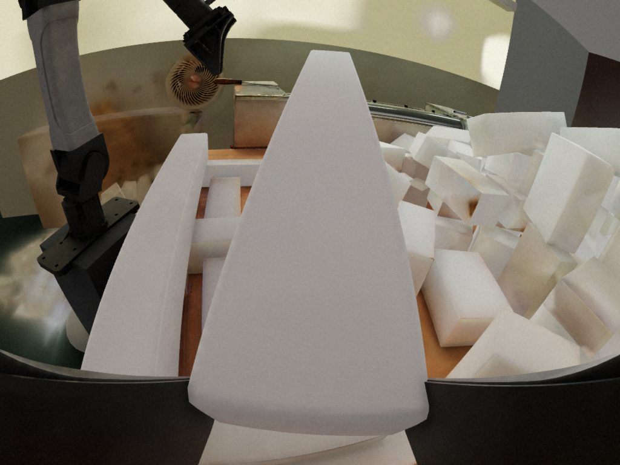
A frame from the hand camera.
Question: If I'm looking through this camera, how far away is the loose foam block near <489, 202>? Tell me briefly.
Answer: Maybe 335 mm.

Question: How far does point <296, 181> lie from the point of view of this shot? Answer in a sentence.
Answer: It's about 124 mm away.

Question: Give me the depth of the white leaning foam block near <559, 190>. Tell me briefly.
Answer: 239 mm.

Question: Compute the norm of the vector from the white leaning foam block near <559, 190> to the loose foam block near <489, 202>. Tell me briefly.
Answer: Best guess: 105 mm.

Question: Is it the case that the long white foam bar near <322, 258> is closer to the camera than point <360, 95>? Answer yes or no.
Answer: Yes.

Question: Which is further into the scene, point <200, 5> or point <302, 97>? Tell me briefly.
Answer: Point <200, 5>, I'd say.

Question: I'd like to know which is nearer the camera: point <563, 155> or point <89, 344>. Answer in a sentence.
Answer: Point <89, 344> is the nearer one.

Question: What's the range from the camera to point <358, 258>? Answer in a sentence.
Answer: Point <358, 258> sits about 93 mm away.

